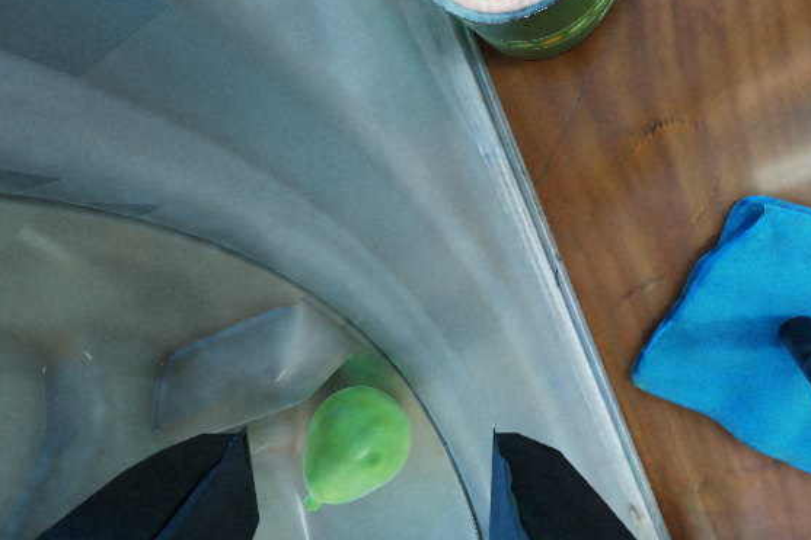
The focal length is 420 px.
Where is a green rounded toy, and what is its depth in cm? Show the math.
Location: (361, 460)
Opposite edges: (356, 385), (356, 498)
Size in the image = 498 - 385 = 113 px
Physical size ≈ 3.6 cm
Depth = focal length · physical size / size in the image = 420 · 3.6 / 113 = 13.4 cm
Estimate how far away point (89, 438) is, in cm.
12.7
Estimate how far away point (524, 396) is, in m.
0.159
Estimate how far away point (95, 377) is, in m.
0.132
